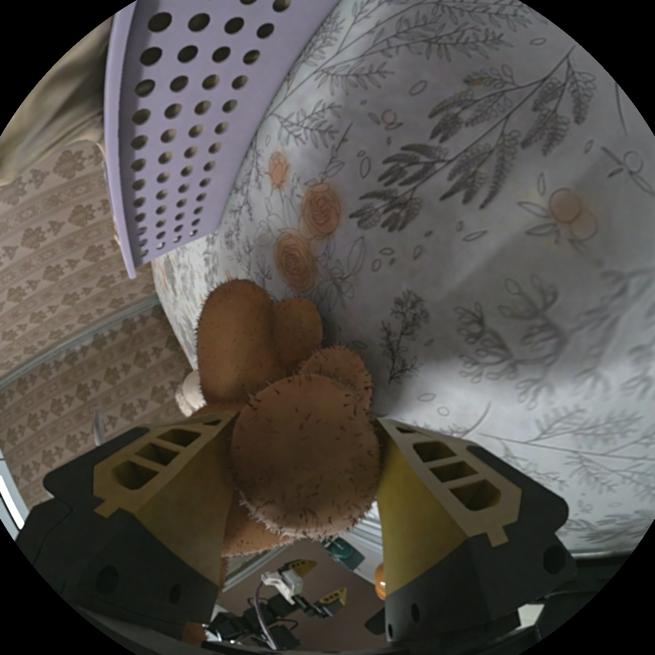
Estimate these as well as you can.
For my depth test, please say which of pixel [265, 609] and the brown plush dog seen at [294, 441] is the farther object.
pixel [265, 609]
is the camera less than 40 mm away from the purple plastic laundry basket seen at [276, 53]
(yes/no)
no
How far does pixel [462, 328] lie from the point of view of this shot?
approximately 92 mm
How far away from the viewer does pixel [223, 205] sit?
approximately 176 mm
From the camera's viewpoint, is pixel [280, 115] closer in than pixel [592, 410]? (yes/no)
no
